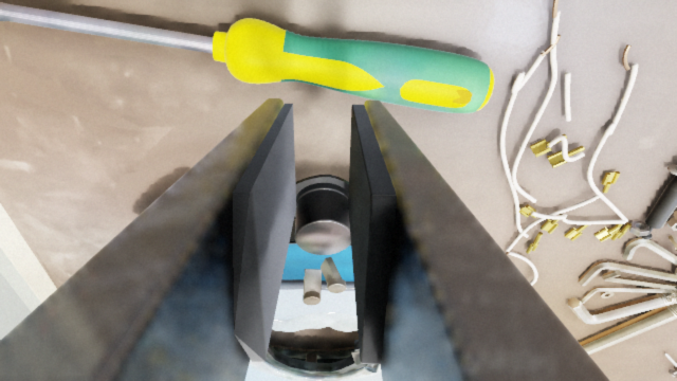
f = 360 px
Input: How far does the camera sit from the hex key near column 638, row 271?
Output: About 26 centimeters.
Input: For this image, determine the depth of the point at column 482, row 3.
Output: Somewhere near 15 centimeters.
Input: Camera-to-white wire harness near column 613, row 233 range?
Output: That's 24 centimeters.
